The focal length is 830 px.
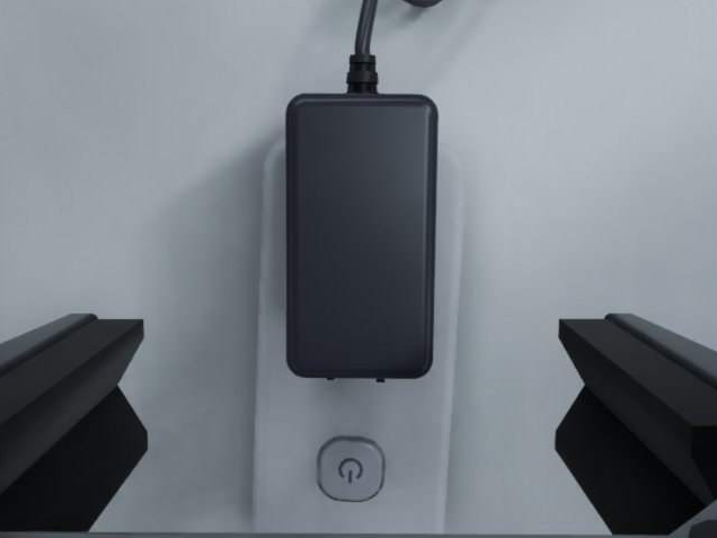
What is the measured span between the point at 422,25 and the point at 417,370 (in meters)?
0.110

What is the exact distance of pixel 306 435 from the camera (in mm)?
212

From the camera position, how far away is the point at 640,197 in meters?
0.235

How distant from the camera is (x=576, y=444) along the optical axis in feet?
0.407

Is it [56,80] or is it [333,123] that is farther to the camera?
[56,80]

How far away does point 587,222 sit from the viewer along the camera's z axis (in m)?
0.236

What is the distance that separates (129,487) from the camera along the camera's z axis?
24.7 centimetres

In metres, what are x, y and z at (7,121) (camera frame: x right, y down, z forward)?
(-0.099, -0.042, 0.233)

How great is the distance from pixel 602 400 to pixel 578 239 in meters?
0.121

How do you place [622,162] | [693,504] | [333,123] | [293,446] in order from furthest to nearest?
[622,162] > [293,446] > [333,123] > [693,504]

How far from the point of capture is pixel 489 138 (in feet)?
0.766

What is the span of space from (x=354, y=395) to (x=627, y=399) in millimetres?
118

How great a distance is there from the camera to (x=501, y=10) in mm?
229

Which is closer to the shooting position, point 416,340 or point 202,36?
point 416,340

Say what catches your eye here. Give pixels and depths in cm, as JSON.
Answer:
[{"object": "black power adapter cable", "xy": [372, 3], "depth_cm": 19.1}]

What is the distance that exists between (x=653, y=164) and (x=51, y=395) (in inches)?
7.45

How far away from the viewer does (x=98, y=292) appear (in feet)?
0.786

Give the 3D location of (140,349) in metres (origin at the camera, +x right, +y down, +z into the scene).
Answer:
(-0.064, 0.023, 0.242)
